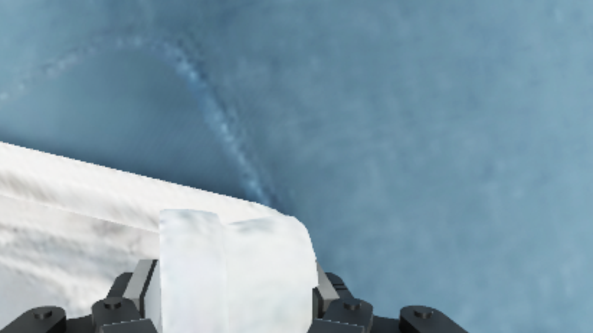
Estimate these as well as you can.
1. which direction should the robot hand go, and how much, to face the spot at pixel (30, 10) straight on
97 mm left; 103 mm up
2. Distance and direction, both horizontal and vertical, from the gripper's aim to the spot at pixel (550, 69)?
158 mm right; 75 mm up
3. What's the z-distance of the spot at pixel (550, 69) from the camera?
Roughly 272 mm
